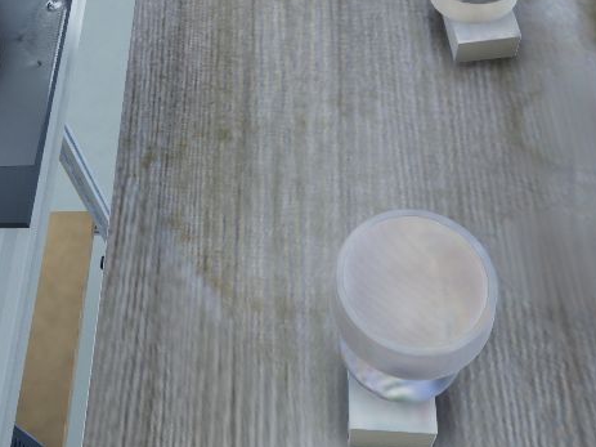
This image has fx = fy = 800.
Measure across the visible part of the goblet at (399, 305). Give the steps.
True size: about 4.8 cm
Edges: (329, 305), (495, 305)
Apparent size = 495 - 329 = 166 px
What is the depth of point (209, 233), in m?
0.360
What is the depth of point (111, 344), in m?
0.338
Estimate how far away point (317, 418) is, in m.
0.308
